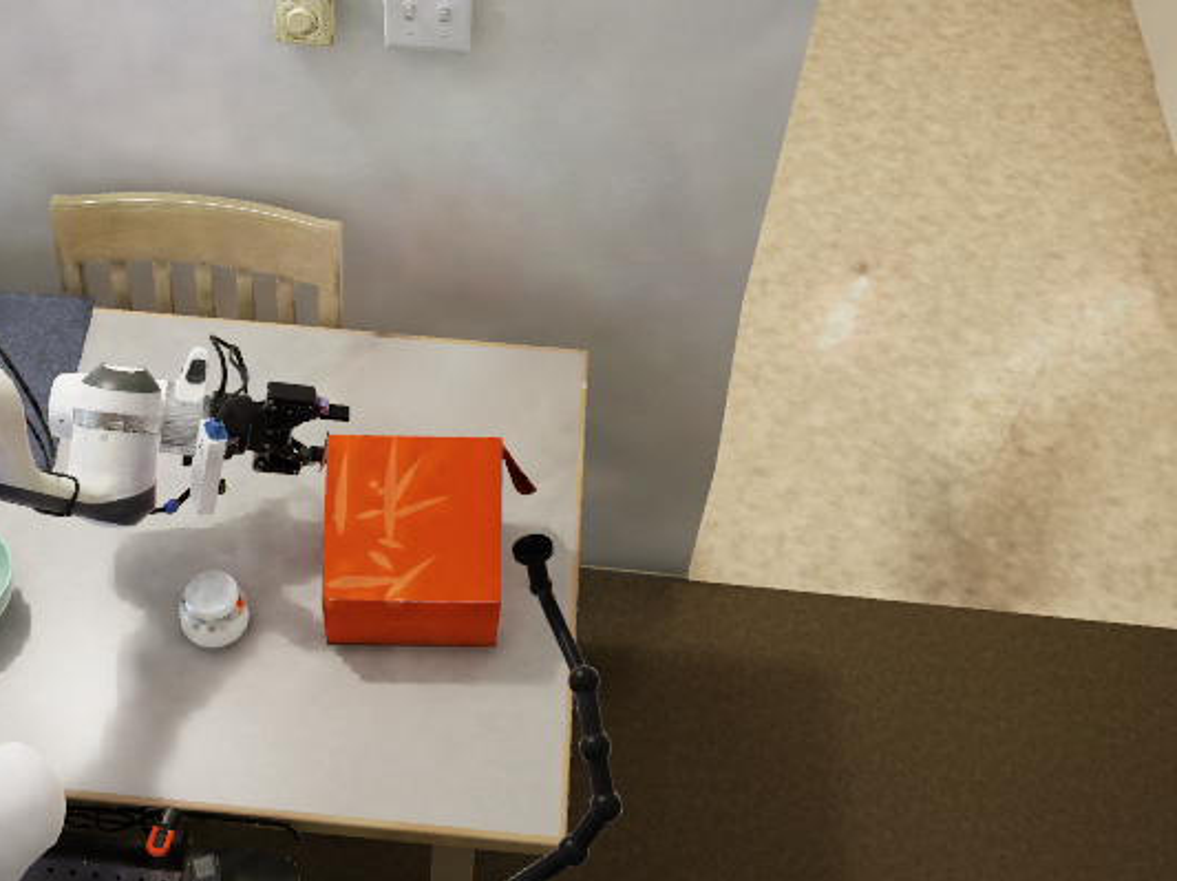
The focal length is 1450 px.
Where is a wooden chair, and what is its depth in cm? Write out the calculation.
Position in the image: (93, 224)
Opposite edges: (55, 243), (342, 268)
Size in the image = √((342 - 55)² + (268 - 243)²) = 288 px
Real size ≈ 41.8 cm
Distance from the camera = focal length · real size / size in the image = 1450 · 41.8 / 288 = 210.5 cm
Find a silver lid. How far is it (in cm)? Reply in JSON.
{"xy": [199, 592], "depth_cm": 174.4}
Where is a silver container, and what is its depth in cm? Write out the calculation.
Position in the image: (213, 637)
Opposite edges: (181, 625), (247, 612)
Size in the image = √((247 - 181)² + (625 - 612)²) = 67 px
Real size ≈ 7.9 cm
Distance from the camera = focal length · real size / size in the image = 1450 · 7.9 / 67 = 171.0 cm
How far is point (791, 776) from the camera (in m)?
2.509
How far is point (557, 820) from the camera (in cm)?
164.4
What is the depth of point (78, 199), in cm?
205.9
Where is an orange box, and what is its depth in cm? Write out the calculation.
Position in the image: (427, 533)
Opposite edges: (421, 646), (428, 437)
Size in the image = √((428 - 421)² + (646 - 437)²) = 209 px
Real size ≈ 25.8 cm
Distance from the camera = focal length · real size / size in the image = 1450 · 25.8 / 209 = 179.0 cm
